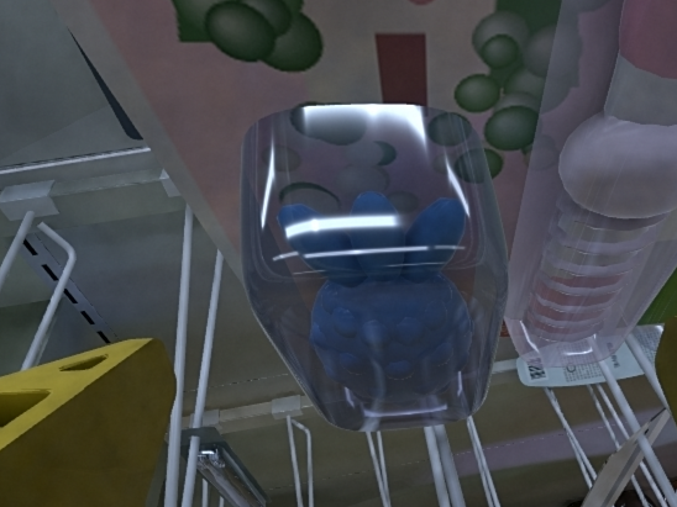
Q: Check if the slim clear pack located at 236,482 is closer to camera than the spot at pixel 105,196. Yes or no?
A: Yes.
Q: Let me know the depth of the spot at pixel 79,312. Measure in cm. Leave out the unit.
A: 46.1
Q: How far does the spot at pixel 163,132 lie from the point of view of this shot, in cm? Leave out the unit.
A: 6.4
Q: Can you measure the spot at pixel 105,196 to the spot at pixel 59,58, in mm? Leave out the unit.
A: 88
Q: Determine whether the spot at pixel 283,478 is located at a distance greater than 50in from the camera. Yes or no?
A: No.
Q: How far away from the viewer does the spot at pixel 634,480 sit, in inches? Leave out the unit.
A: 19.8
